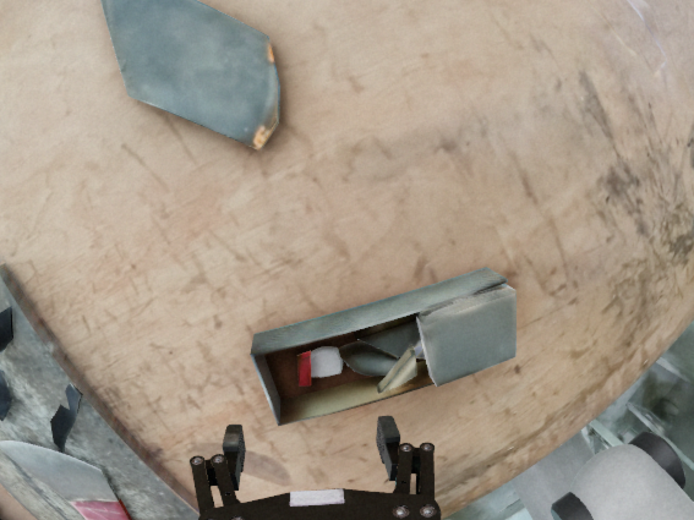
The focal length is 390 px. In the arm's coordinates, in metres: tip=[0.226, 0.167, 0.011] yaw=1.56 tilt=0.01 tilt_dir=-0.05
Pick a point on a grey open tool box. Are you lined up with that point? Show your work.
Grey open tool box: pixel (278, 377)
Spot straight below the gripper: (304, 369)
Gap right in the picture ≈ -0.019 m
Gap up in the picture ≈ -0.013 m
Picture right, in the arm's axes = (cos(yaw), sin(yaw)) = (cos(1.56), sin(1.56)) = (0.011, 1.000)
Picture up, in the arm's axes = (-sin(yaw), cos(yaw)) = (-1.000, 0.011)
Move = gap right × picture right + gap up × picture up = -0.019 × (0.011, 1.000) + (-0.013) × (-1.000, 0.011) = (0.013, -0.019) m
Target = tip + move = (0.226, 0.167) + (0.013, -0.019) = (0.239, 0.148) m
Length of the move = √(0.013² + (-0.019)²) = 0.023 m
Lined up (within 0.02 m)? 0.023 ≥ 0.02, so no
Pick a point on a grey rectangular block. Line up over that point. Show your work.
Grey rectangular block: pixel (460, 345)
Spot straight below the gripper: (304, 369)
Gap right in the picture ≈ 0.098 m
Gap up in the picture ≈ 0.021 m
Picture right, in the arm's axes = (cos(yaw), sin(yaw)) = (cos(1.56), sin(1.56)) = (0.011, 1.000)
Picture up, in the arm's axes = (-sin(yaw), cos(yaw)) = (-1.000, 0.011)
Move = gap right × picture right + gap up × picture up = 0.098 × (0.011, 1.000) + 0.021 × (-1.000, 0.011) = (-0.020, 0.098) m
Target = tip + move = (0.226, 0.167) + (-0.020, 0.098) = (0.206, 0.265) m
Length of the move = √((-0.020)² + 0.098²) = 0.100 m
Lined up already (within 0.02 m)? 0.100 ≥ 0.02, so no
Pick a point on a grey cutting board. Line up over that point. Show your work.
Grey cutting board: pixel (121, 464)
Spot straight below the gripper: (304, 369)
Gap right in the picture ≈ -0.158 m
Gap up in the picture ≈ -0.099 m
Picture right, in the arm's axes = (cos(yaw), sin(yaw)) = (cos(1.56), sin(1.56)) = (0.011, 1.000)
Picture up, in the arm's axes = (-sin(yaw), cos(yaw)) = (-1.000, 0.011)
Move = gap right × picture right + gap up × picture up = -0.158 × (0.011, 1.000) + (-0.099) × (-1.000, 0.011) = (0.097, -0.159) m
Target = tip + move = (0.226, 0.167) + (0.097, -0.159) = (0.323, 0.008) m
Length of the move = √(0.097² + (-0.159)²) = 0.186 m
Lined up already (within 0.02 m)? 0.186 ≥ 0.02, so no
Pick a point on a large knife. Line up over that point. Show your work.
Large knife: pixel (71, 471)
Spot straight below the gripper: (304, 369)
Gap right in the picture ≈ -0.214 m
Gap up in the picture ≈ -0.114 m
Picture right, in the arm's axes = (cos(yaw), sin(yaw)) = (cos(1.56), sin(1.56)) = (0.011, 1.000)
Picture up, in the arm's axes = (-sin(yaw), cos(yaw)) = (-1.000, 0.011)
Move = gap right × picture right + gap up × picture up = -0.214 × (0.011, 1.000) + (-0.114) × (-1.000, 0.011) = (0.112, -0.215) m
Target = tip + move = (0.226, 0.167) + (0.112, -0.215) = (0.338, -0.048) m
Length of the move = √(0.112² + (-0.215)²) = 0.242 m
Lined up already (within 0.02 m)? 0.242 ≥ 0.02, so no
